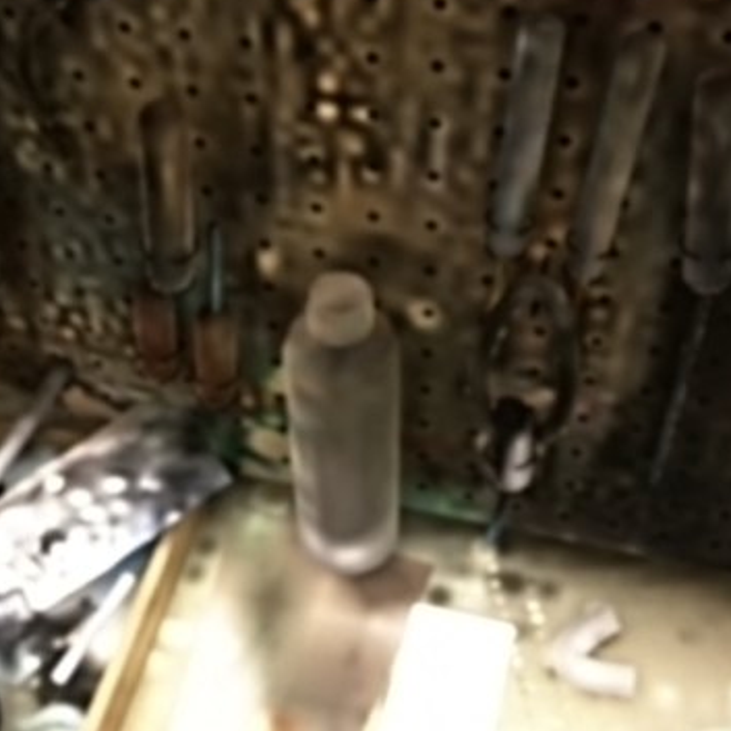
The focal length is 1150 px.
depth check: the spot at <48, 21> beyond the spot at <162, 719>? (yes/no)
No.
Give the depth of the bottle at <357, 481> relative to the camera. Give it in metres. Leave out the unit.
0.542
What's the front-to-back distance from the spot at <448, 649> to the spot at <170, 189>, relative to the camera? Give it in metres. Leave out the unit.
0.187
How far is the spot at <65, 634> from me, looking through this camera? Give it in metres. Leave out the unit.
0.569
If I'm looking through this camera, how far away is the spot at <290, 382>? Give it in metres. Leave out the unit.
0.510
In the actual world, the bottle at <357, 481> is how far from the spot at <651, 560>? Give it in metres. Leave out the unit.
0.173
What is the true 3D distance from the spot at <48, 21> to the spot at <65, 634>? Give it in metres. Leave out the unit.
0.293
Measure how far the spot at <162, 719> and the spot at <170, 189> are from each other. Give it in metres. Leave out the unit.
0.253
